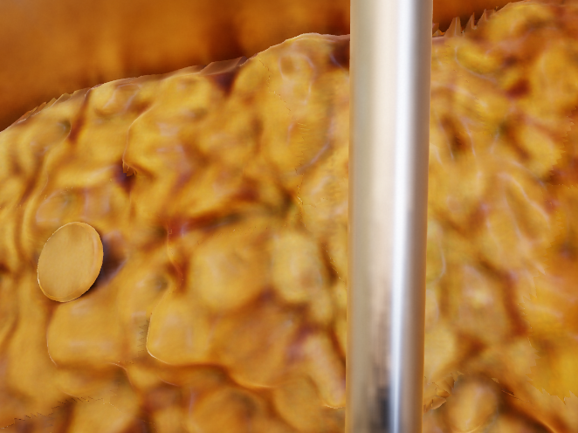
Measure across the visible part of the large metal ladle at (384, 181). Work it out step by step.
Actual size ~ 1.7 cm
Edges: (348, 181), (428, 181)
Size in pixels = 428 - 348 = 80 px
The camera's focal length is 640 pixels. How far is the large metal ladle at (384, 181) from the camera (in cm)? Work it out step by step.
Distance = focal length * actual size / size in pixels = 640 * 1.7 / 80 = 13.6 cm
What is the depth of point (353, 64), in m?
0.137
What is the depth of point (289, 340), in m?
0.211
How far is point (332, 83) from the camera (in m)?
0.253
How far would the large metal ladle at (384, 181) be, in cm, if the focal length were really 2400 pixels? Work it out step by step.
Distance = focal length * actual size / size in pixels = 2400 * 1.7 / 80 = 51.0 cm
